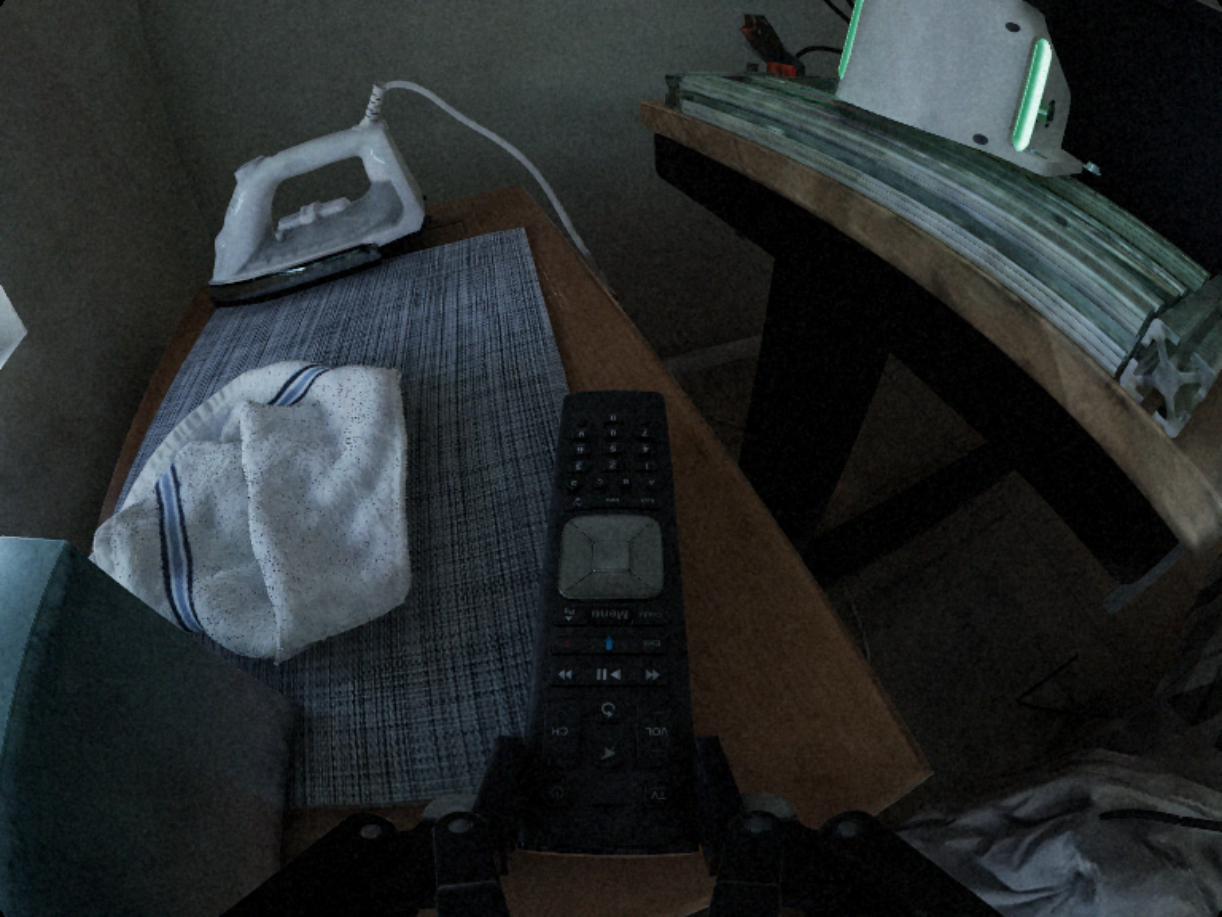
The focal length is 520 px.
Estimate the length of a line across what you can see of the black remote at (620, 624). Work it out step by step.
Actual size ≈ 4.7 cm
Endpoints: (534, 624), (685, 624)
Apparent size = 685 - 534 = 151 px
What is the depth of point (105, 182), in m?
0.339
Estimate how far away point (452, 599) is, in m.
0.214
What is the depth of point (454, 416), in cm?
28.9
